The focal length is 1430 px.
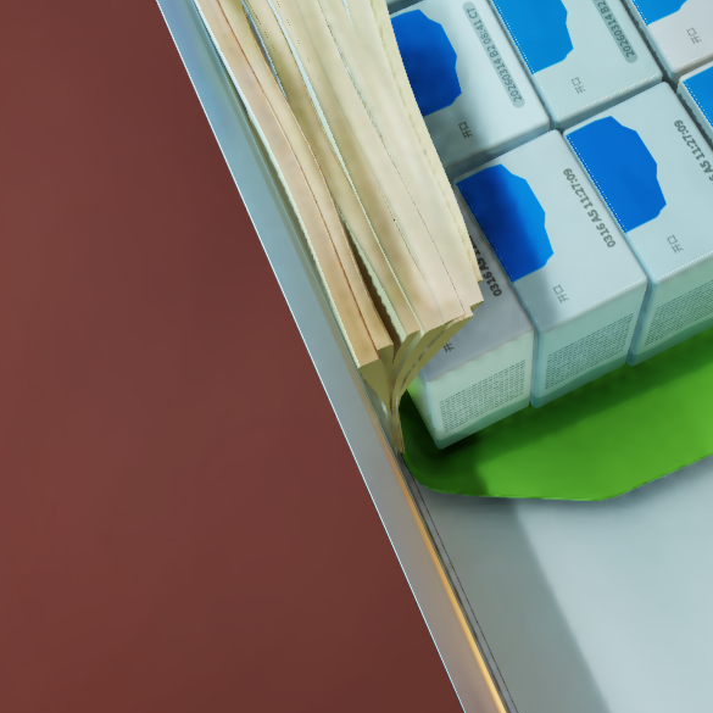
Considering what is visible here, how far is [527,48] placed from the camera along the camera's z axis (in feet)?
1.678

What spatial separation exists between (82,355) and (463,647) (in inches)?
38.46

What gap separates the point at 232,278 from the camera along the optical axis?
140.4 centimetres

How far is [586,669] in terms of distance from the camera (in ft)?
1.833

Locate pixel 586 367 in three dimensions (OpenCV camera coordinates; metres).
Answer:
(0.089, 0.004, 0.557)

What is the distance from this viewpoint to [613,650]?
1.837ft

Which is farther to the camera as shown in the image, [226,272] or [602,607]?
[226,272]

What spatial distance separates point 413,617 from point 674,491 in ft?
2.459

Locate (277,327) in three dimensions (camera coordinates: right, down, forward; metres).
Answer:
(-0.077, -0.029, 1.385)

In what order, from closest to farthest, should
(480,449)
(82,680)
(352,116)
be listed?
(352,116), (480,449), (82,680)

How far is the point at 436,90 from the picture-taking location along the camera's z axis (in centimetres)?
51.0

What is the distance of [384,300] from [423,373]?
4.6 cm

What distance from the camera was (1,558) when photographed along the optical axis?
135.8cm

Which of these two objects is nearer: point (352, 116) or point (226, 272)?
point (352, 116)

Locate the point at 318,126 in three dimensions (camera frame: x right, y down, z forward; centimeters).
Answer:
(-1.2, -7.5, 46.0)

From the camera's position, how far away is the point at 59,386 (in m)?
1.396

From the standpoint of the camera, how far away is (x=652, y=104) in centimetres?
50.1

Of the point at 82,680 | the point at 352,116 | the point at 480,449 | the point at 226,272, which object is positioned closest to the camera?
the point at 352,116

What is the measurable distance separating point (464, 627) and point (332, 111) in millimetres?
176

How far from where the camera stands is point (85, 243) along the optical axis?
4.704 ft

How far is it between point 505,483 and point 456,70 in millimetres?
162

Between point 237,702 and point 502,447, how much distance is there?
2.602 ft
